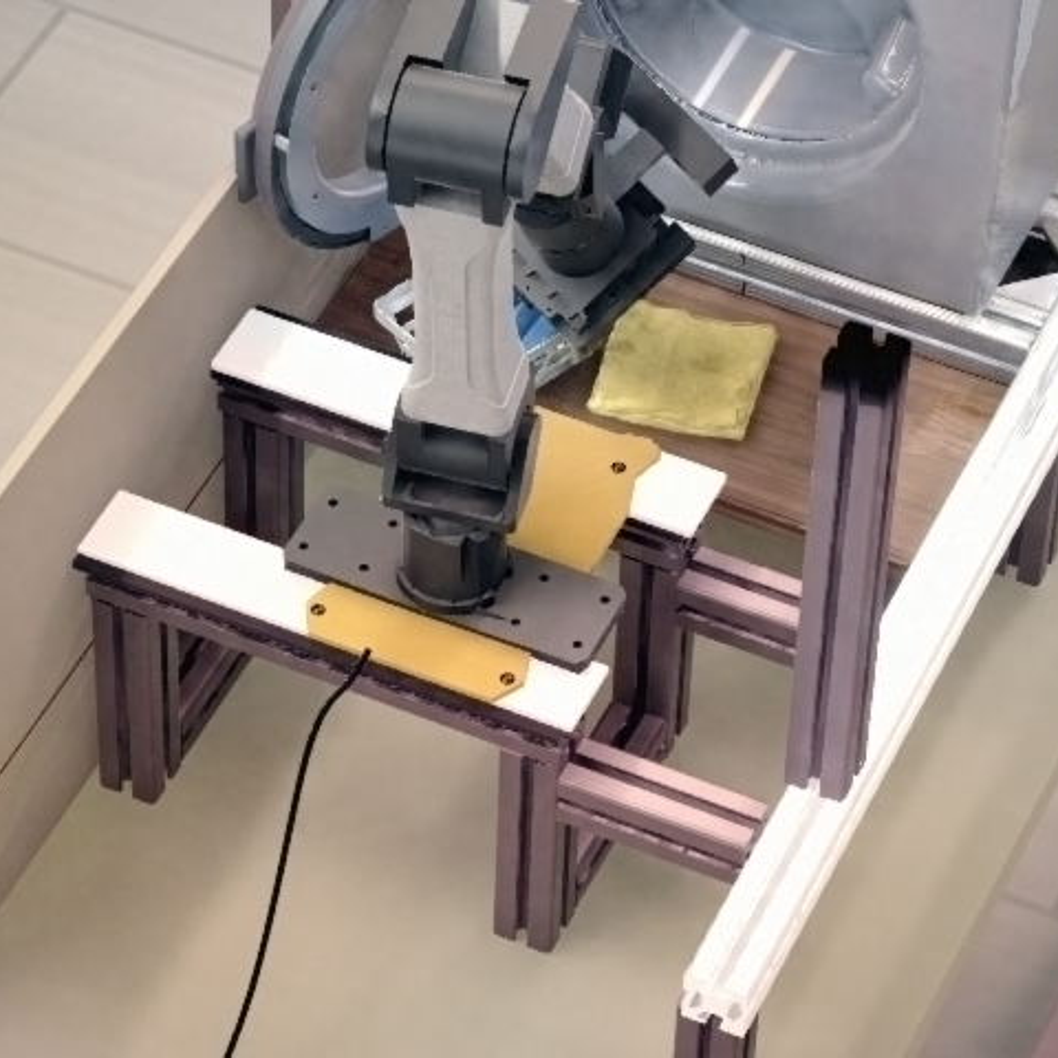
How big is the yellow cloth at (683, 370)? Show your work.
Actual size ≈ 10.3 cm
Endpoints: (604, 355), (760, 385)
Size in the image = sqrt((760 - 604)^2 + (385 - 355)^2) = 159 px
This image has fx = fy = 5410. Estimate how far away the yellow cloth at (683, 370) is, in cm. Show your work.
Distance = focal length * actual size / size in the image = 5410 * 10.3 / 159 = 350.5 cm
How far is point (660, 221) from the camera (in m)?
3.354
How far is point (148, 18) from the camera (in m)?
5.016
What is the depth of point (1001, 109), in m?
3.364
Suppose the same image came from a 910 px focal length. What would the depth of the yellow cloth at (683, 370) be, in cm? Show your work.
Distance = focal length * actual size / size in the image = 910 * 10.3 / 159 = 58.9 cm
